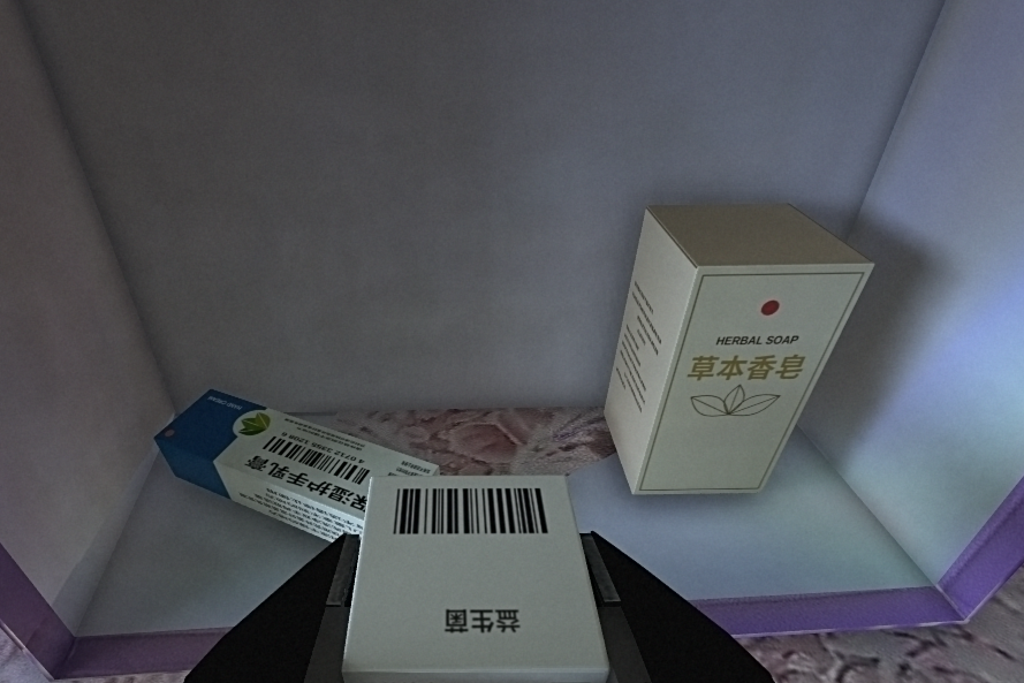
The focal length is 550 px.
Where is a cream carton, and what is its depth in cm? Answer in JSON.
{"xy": [735, 370], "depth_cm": 17.8}
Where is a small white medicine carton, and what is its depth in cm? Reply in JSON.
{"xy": [472, 640], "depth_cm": 8.5}
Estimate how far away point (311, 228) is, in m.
0.213
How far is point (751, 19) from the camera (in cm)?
17.6
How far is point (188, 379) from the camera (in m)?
0.253
